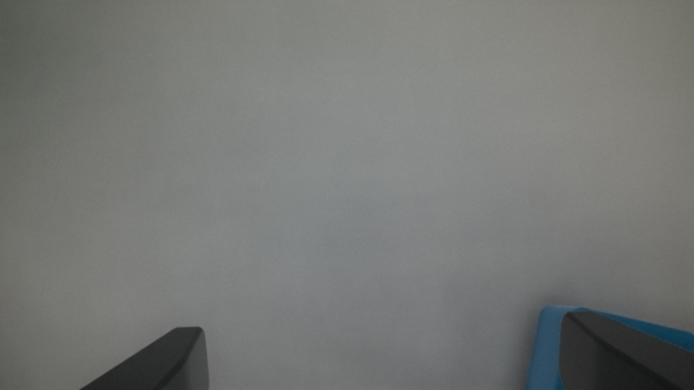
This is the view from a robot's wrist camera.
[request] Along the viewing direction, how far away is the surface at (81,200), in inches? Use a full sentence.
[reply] The camera is separated from the surface at (81,200) by 6.9 inches.
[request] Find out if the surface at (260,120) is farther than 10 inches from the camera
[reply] Nope.
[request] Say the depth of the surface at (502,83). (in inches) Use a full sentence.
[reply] The distance between the lens and the surface at (502,83) is 7.1 inches.
